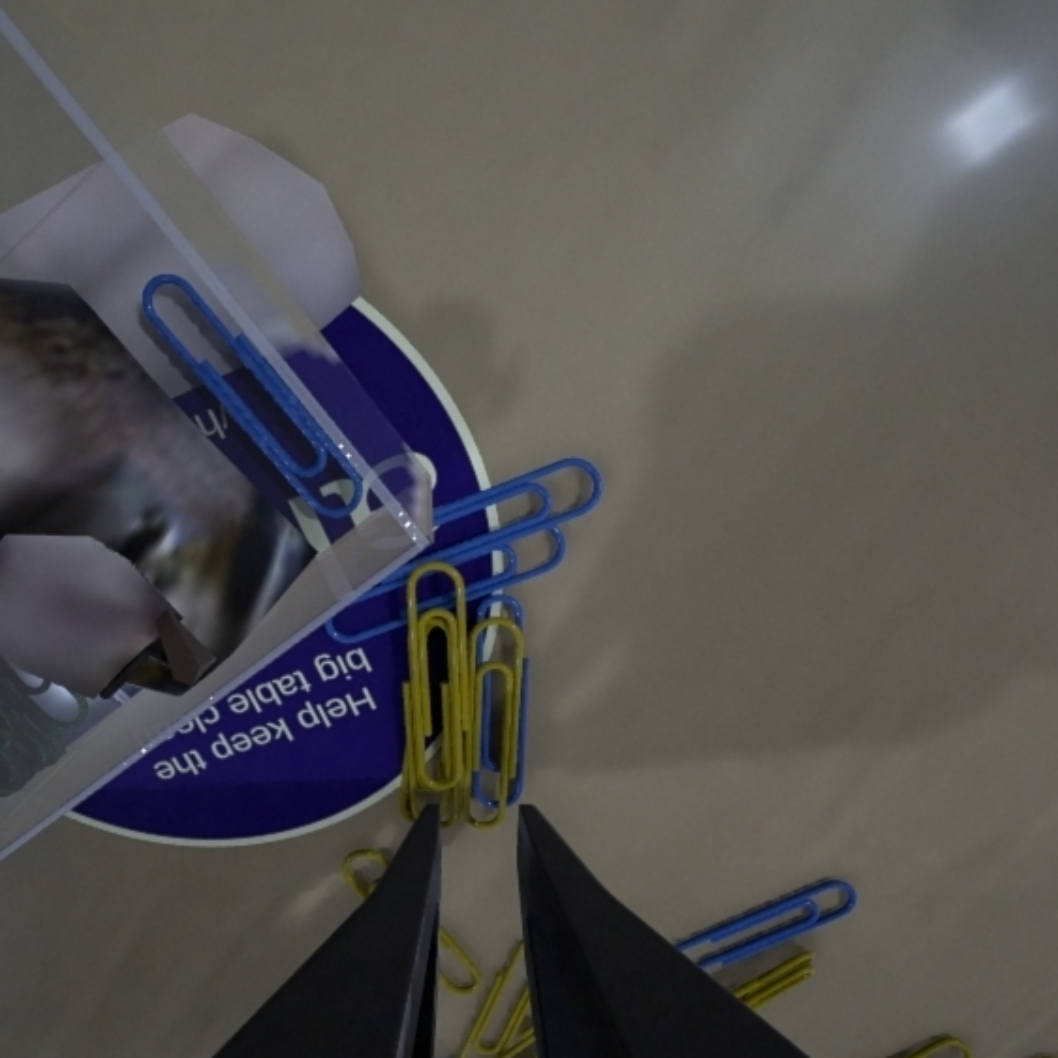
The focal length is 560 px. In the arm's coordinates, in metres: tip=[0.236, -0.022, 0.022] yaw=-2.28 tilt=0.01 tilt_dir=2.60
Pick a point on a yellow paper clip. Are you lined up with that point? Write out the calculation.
Yellow paper clip: pixel (506, 767)
Going straight down, the gripper lands at: (476, 785)
Gap right in the picture ≈ 0.006 m
Gap up in the picture ≈ 0.007 m
Picture right, in the arm's axes = (cos(yaw), sin(yaw)) = (cos(-2.28), sin(-2.28)) = (-0.651, -0.759)
Picture up, in the arm's axes = (-sin(yaw), cos(yaw)) = (0.759, -0.651)
Move = gap right × picture right + gap up × picture up = 0.006 × (-0.651, -0.759) + 0.007 × (0.759, -0.651) = (0.001, -0.009) m
Goal = tip + move = (0.236, -0.022) + (0.001, -0.009) = (0.237, -0.031) m
Length of the move = √(0.001² + (-0.009)²) = 0.009 m
Lined up (within 0.02 m)? 0.009 < 0.02, so yes
